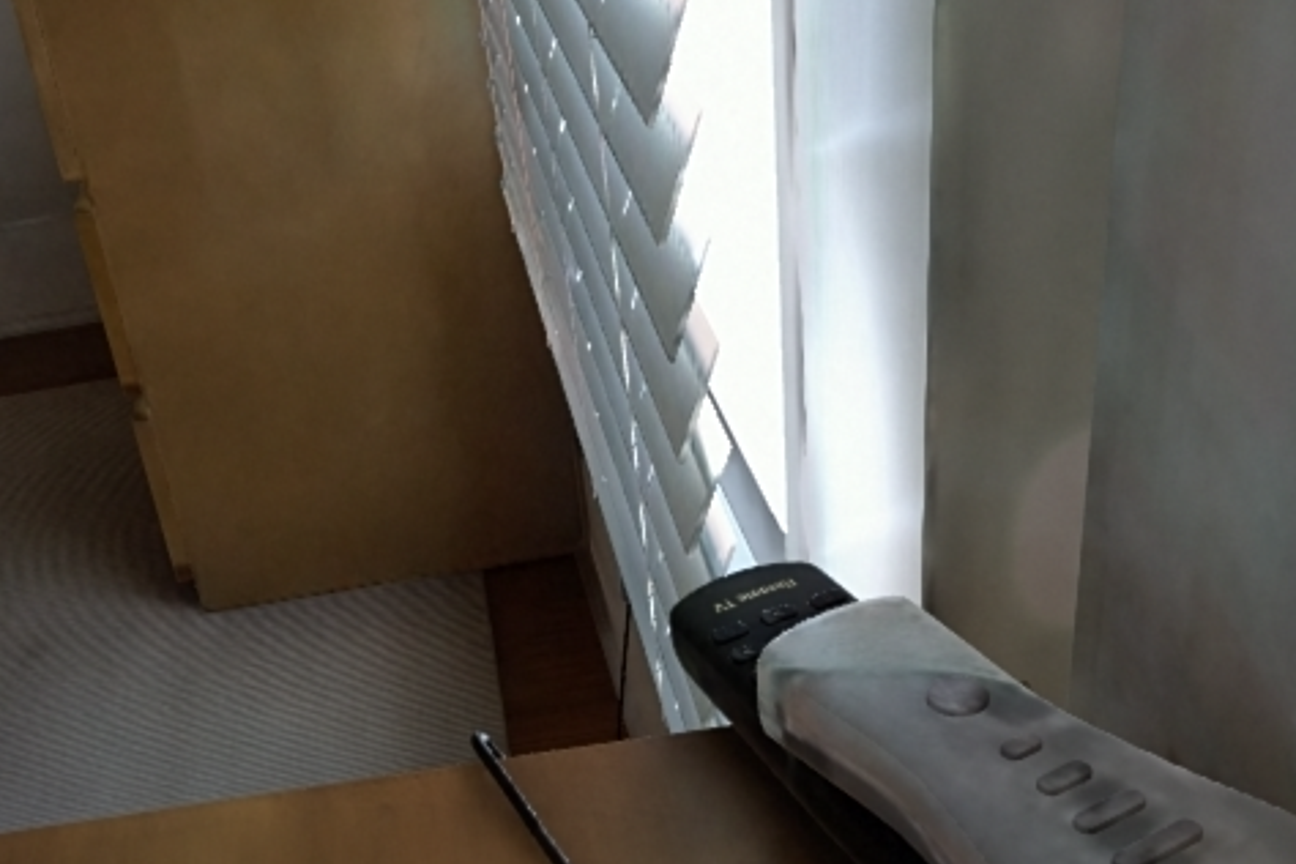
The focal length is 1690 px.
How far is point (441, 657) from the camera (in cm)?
177.0
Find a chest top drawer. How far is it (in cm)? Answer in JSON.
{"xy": [28, 23], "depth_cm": 154.9}
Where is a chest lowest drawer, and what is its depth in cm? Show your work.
Pixel: (170, 534)
Endpoints: (135, 402), (186, 578)
Span in the image = sqrt((186 - 135)^2 + (578 - 402)^2) = 183 px
Physical span ≈ 20.7 cm
Depth = focal length * physical span / span in the image = 1690 * 20.7 / 183 = 191.2 cm
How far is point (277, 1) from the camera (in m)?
1.558
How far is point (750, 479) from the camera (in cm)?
108.8
